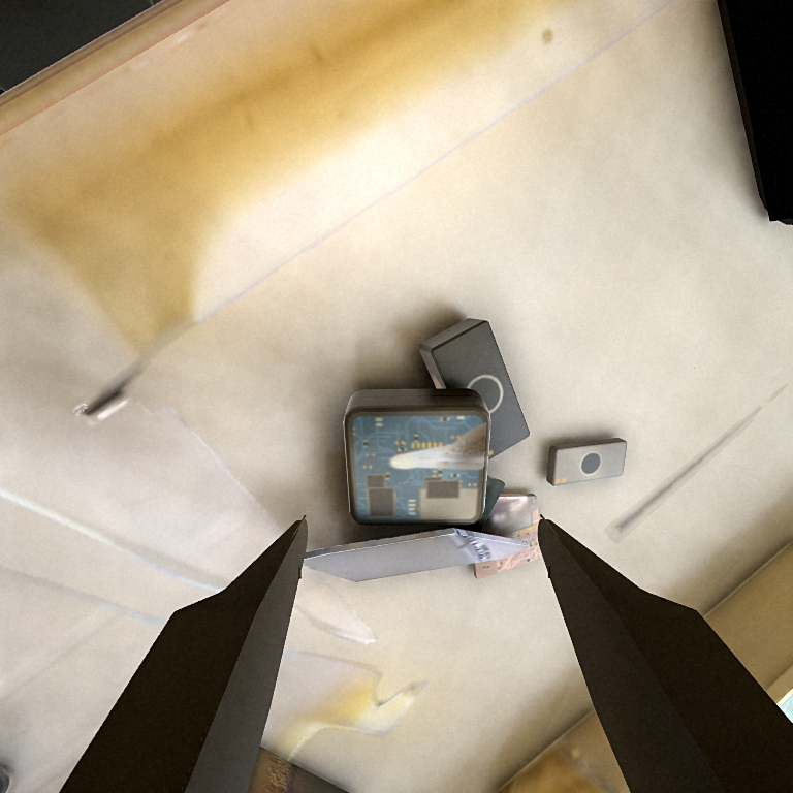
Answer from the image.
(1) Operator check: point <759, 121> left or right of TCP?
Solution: The answer is right.
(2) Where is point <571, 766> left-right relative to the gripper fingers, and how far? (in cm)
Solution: About 7.2cm right.
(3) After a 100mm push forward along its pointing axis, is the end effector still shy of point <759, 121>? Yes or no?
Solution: No
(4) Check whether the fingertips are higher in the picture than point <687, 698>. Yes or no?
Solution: Yes.
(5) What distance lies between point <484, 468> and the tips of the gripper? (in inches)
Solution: My estimate: 1.1in.
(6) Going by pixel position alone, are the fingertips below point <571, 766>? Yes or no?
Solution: No.
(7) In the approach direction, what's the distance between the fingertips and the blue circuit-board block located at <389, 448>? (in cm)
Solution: Close to 1.9cm.
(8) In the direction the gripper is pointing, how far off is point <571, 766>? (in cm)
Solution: I'd say 3.5cm.
